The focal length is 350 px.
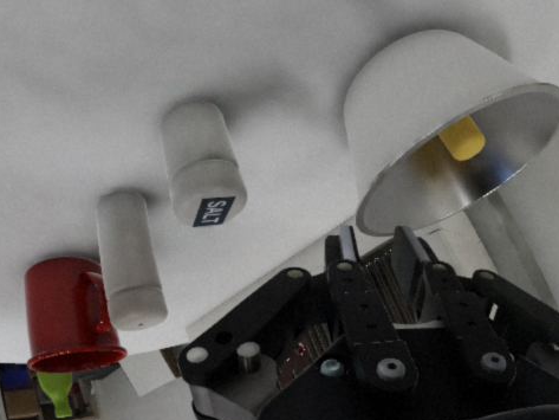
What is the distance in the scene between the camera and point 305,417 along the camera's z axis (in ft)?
0.219

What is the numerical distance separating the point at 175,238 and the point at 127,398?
1.550m

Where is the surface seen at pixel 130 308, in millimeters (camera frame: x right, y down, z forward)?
(-85, 54, 181)

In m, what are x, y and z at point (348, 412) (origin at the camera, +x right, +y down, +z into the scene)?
(0.014, 0.044, 0.067)

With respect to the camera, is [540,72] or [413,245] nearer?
[413,245]

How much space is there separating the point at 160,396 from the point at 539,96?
1.457 m

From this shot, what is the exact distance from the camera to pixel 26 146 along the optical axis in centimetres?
15.7

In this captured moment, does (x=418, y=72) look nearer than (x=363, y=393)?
No

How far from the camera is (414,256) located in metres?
0.133

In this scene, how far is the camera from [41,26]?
0.110 meters

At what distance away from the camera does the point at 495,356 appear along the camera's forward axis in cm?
6.6

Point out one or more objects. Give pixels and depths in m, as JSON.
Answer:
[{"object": "green bottle-shaped container", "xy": [60, 385], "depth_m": 0.298}, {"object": "toy shaker", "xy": [213, 185], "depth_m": 0.153}, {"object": "mug", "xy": [71, 304], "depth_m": 0.237}, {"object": "toy pot", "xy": [409, 112], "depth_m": 0.149}]

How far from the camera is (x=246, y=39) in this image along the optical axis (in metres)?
0.157

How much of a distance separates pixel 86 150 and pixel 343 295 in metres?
0.163

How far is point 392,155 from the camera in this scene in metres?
0.152

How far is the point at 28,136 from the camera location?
0.502 ft

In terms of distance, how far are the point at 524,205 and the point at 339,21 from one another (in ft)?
1.762

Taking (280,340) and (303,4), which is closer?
(280,340)
